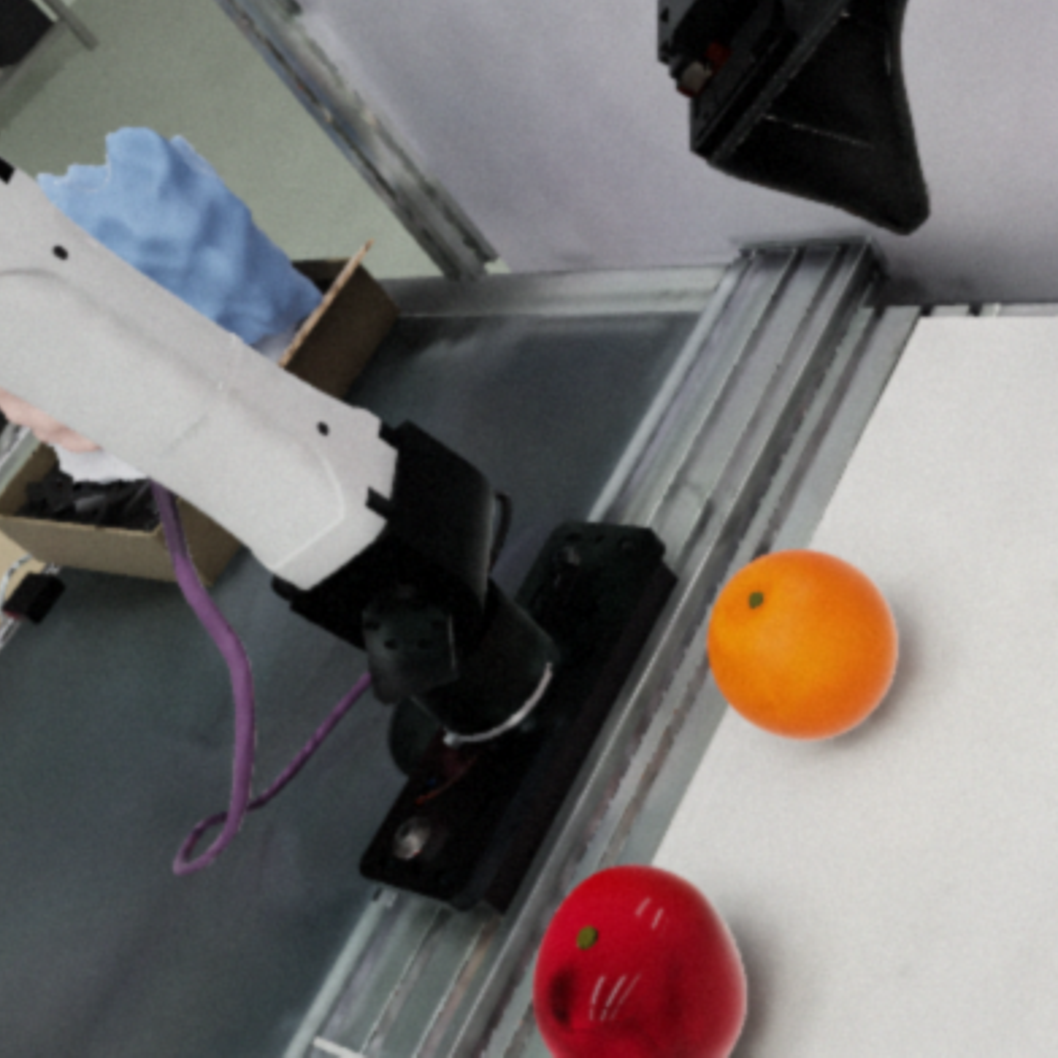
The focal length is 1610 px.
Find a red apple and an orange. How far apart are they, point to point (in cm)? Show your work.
Red apple: at (650, 943), depth ≈ 56.6 cm
Orange: at (832, 639), depth ≈ 63.5 cm
Difference in the image plane ≈ 11.8 cm
Depth difference = 63.5 − 56.6 = 6.9 cm
Straight-line distance = √(difference in the image plane² + depth difference²) = √(11.8² + 6.9²) = 13.7 cm
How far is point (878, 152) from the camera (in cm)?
50.2
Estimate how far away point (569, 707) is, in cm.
73.7
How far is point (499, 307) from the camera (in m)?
1.05
